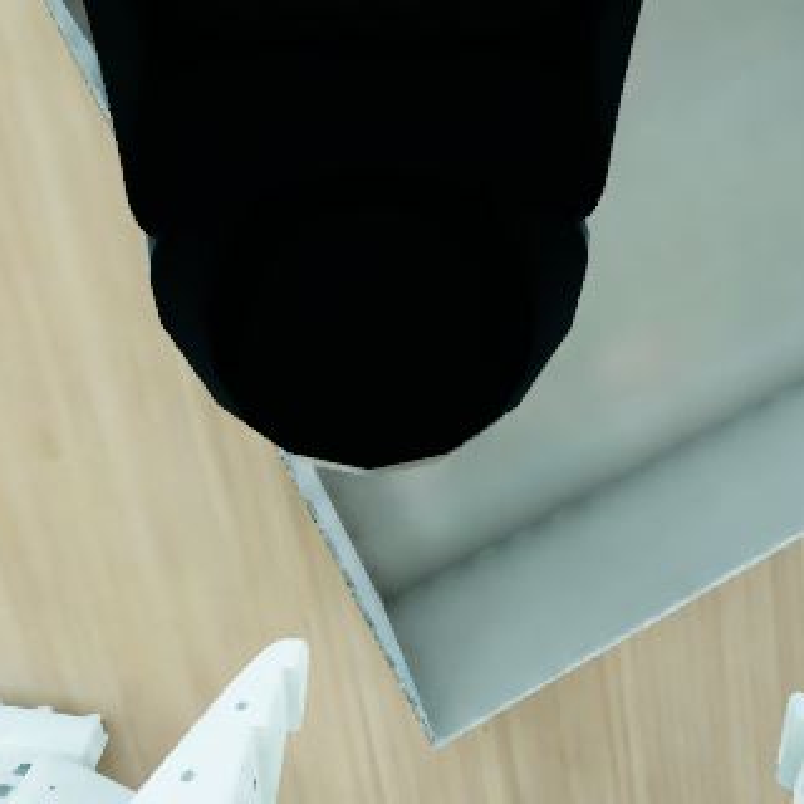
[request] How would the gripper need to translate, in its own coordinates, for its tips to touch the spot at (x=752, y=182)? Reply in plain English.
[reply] Go 13.4 cm to the right, 7.9 cm up and 14.4 cm forward.
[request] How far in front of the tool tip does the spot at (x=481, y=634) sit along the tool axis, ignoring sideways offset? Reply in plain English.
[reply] It's 5.6 cm.
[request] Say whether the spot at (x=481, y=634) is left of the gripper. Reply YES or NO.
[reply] NO
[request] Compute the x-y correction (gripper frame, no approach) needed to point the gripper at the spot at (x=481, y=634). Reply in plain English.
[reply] The in-plane displacement from the gripper axis to the spot at (x=481, y=634) amounts to 2.5 cm to the right and 4.9 cm down.
